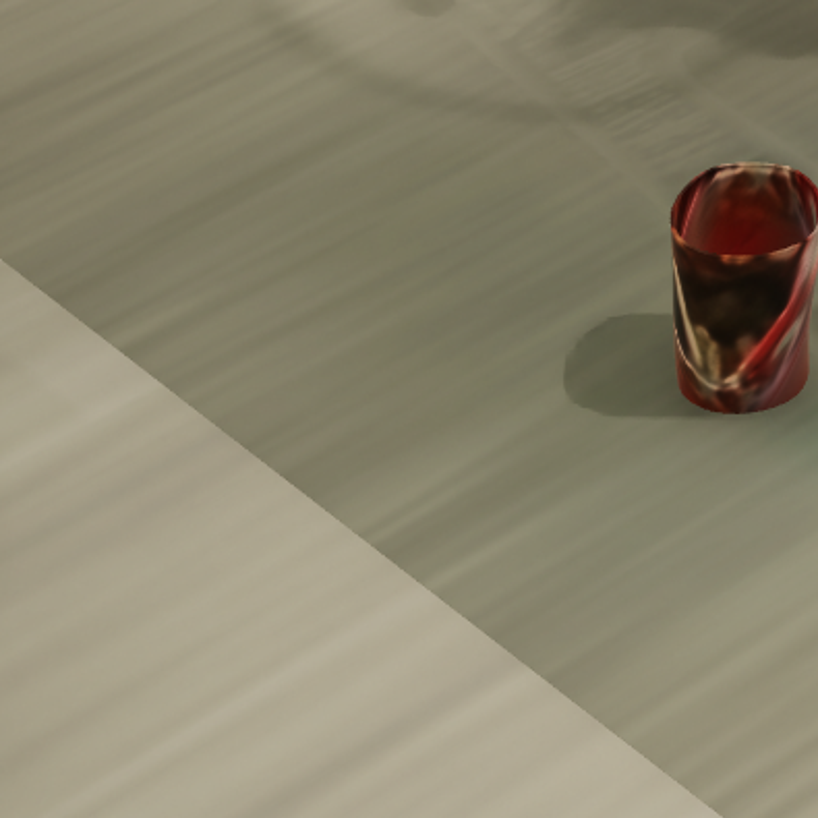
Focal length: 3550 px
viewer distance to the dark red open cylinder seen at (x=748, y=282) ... 1.43 metres
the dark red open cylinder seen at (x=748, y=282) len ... 0.10 metres
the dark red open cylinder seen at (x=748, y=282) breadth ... 0.06 metres
